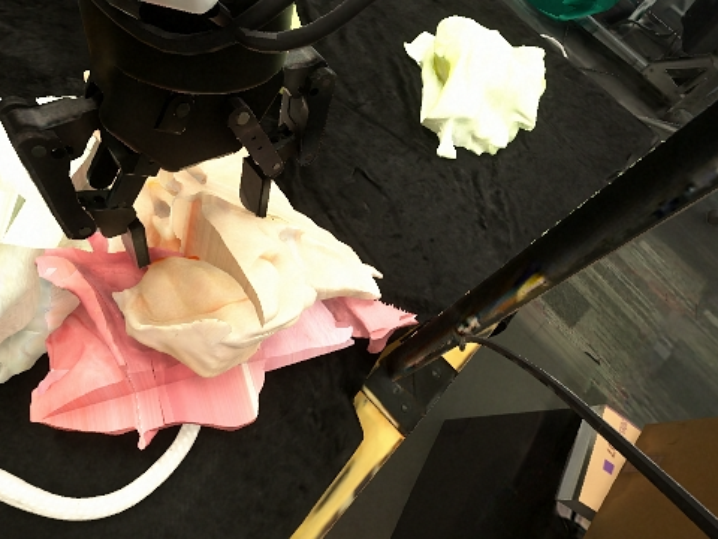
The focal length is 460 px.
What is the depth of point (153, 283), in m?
0.254
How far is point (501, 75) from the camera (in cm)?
52.2
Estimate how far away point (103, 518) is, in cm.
30.2
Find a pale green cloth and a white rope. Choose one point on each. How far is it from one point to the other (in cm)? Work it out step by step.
Pale green cloth: at (488, 78), depth ≈ 51.9 cm
White rope: at (35, 497), depth ≈ 28.3 cm
Gap in the image plane ≈ 50.6 cm
Depth gap = 51.9 - 28.3 = 23.6 cm
Straight-line distance = √(gap in the image plane² + depth gap²) = √(50.6² + 23.6²) = 55.8 cm
